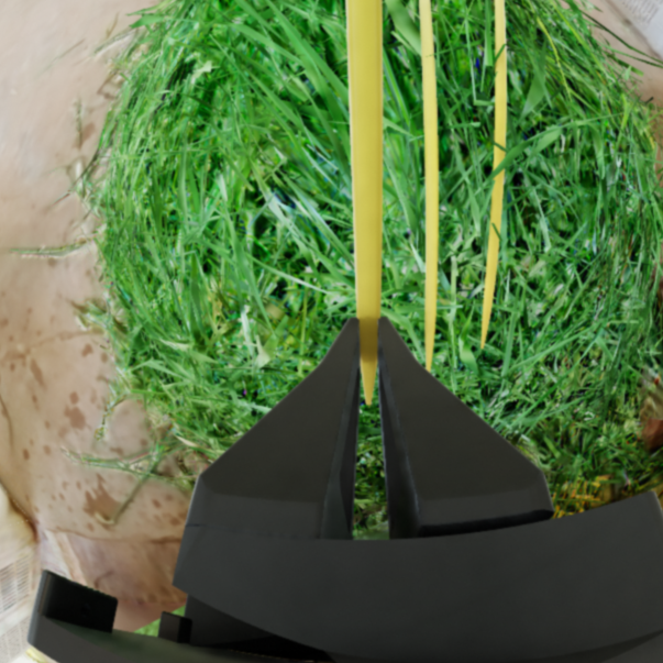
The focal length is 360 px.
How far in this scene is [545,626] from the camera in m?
0.028

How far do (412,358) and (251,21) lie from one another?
0.783 ft

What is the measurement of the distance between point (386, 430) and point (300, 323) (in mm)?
190

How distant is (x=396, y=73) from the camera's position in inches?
6.96

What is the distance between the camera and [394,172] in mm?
198

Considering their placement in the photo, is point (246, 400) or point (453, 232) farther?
point (246, 400)

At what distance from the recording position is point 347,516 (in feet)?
0.292

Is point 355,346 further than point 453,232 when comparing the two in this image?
No

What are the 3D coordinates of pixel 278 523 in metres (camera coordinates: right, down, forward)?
(-0.007, 0.024, 0.042)

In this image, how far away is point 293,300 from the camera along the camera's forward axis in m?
0.285

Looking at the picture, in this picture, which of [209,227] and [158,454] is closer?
[209,227]

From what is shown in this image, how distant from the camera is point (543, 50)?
154mm

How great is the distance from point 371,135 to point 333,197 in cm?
15.9

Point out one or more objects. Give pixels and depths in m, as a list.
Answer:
- yellow leaf (367, 10): 0.053 m

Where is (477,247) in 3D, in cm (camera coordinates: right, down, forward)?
(10.5, -5.9, 24.2)

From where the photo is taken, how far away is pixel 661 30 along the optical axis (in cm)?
32.2

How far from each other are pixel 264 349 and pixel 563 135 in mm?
260

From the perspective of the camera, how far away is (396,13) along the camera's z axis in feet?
0.478
